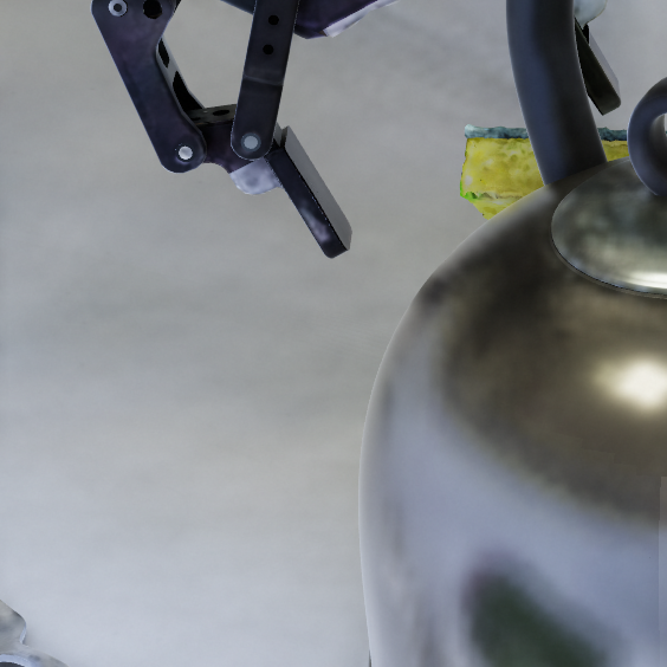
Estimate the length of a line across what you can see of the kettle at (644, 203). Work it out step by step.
Physical size ≈ 5.5 cm
Edges: (631, 289), (664, 77)
Size in the image = √((664 - 631)² + (289 - 77)²) = 215 px
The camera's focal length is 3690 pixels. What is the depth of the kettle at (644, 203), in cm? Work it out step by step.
Distance from the camera = focal length × physical size / size in the image = 3690 × 5.5 / 215 = 94.4 cm
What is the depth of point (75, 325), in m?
1.163
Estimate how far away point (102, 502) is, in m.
1.082
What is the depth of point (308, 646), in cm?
102.1
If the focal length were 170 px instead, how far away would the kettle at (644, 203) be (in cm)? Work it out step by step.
Distance from the camera = focal length × physical size / size in the image = 170 × 5.5 / 215 = 4.3 cm
